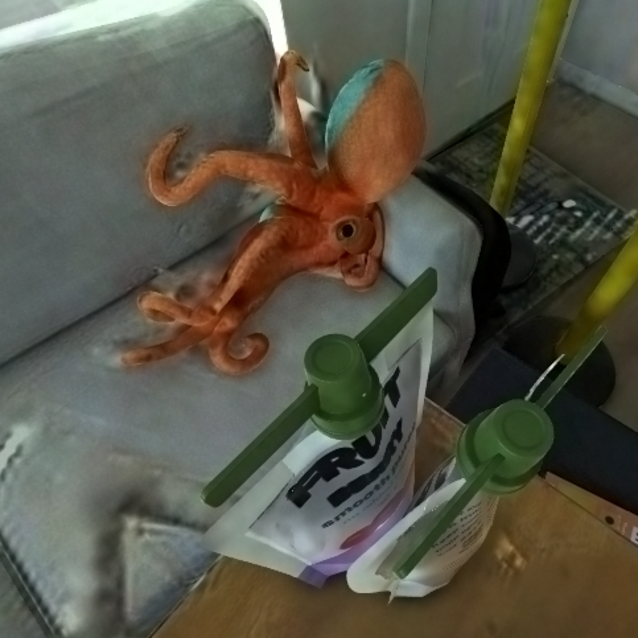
How far off is point 562,422 from whoever took this picture? Tell me briefly.
Answer:
Its depth is about 0.713 m.
Which one is deeper in the image, point 632,377 or point 280,548? Tell me briefly.
Answer:
That would be point 632,377.
Between point 274,587 and point 484,284, how much farther out is the latter? Tell me briefly.
Answer:
Estimated 0.972 m.
Between point 485,285 and point 365,518, what's closest to the camera? Tell me briefly.
Answer:
Looks like point 365,518.
